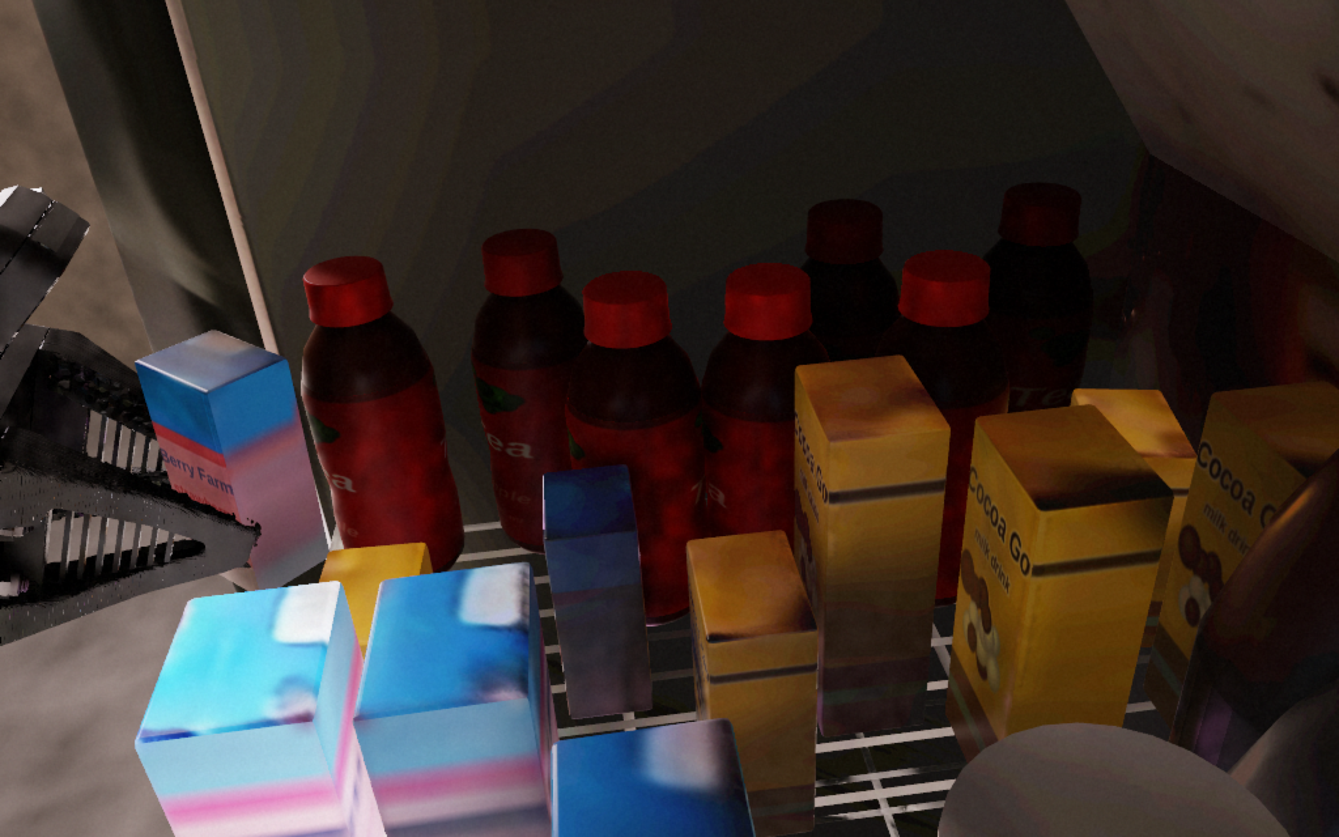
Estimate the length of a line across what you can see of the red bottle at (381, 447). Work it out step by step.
Physical size ≈ 4.9 cm
Edge pixels: (319, 460), (445, 435)
Apparent size = √((445 - 319)² + (460 - 435)²) = 128 px
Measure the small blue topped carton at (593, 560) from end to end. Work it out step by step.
Physical size ≈ 8.8 cm
Edge pixels: (583, 468), (610, 715)
Apparent size = √((610 - 583)² + (715 - 468)²) = 248 px
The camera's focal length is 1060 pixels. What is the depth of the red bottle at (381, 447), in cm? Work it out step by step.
Depth = focal length × physical size / apparent size = 1060 × 4.9 / 128 = 40.6 cm
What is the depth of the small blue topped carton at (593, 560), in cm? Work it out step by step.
Depth = focal length × physical size / apparent size = 1060 × 8.8 / 248 = 37.6 cm
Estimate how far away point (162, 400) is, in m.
0.334
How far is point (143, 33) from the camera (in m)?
0.452
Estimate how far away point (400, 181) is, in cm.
41.3
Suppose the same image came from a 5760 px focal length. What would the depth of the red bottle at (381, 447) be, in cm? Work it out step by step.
Depth = focal length × physical size / apparent size = 5760 × 4.9 / 128 = 220.5 cm
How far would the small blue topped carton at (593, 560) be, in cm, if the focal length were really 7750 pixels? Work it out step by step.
Depth = focal length × physical size / apparent size = 7750 × 8.8 / 248 = 275.0 cm
